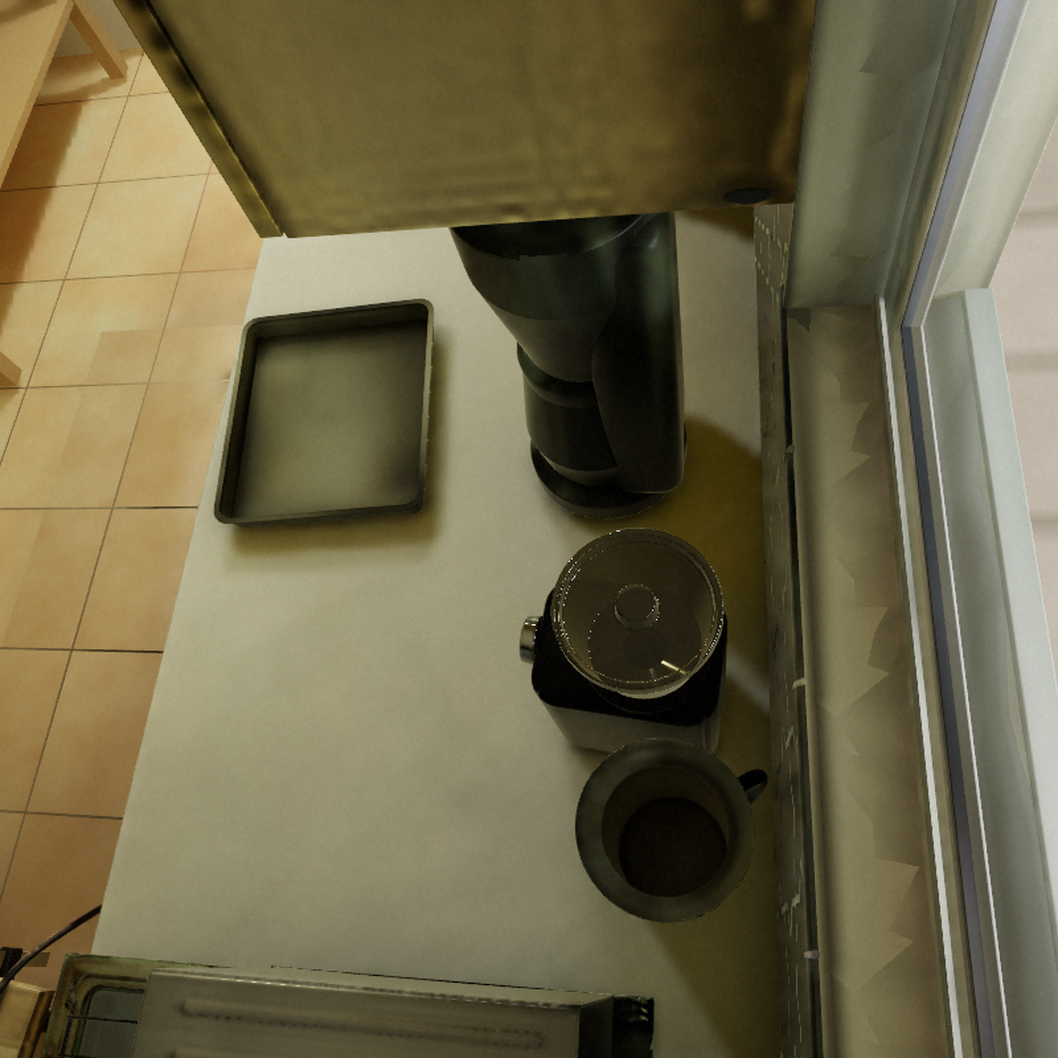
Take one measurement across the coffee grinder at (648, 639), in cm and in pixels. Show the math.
Physical size ~ 16.9 cm
Opposite edges: (519, 638), (727, 641)
Size in pixels = sqrt((727 - 519)**2 + (641 - 638)**2) = 208 px
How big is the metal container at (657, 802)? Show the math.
Physical size ~ 13.0 cm
Opposite edges: (642, 918), (686, 742)
Size in pixels = sqrt((686 - 642)**2 + (918 - 742)**2) = 181 px
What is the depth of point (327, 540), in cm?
105.7
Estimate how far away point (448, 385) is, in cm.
111.5
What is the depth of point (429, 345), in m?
1.11
